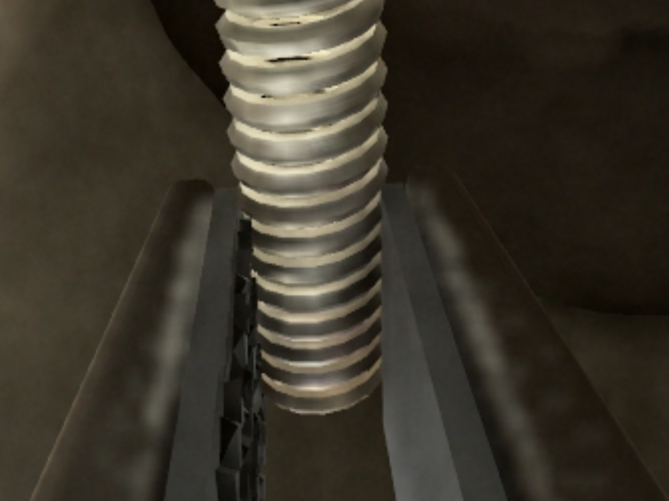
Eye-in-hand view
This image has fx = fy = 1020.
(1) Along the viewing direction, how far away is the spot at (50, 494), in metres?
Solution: 0.046 metres.
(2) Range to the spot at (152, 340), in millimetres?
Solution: 60 millimetres.
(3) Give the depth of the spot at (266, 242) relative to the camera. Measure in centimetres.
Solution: 8.4 centimetres.
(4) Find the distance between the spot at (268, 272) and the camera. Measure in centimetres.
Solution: 8.6 centimetres.
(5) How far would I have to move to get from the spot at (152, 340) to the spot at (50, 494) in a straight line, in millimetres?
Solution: 15 millimetres.
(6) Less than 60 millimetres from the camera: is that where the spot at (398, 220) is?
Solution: No.
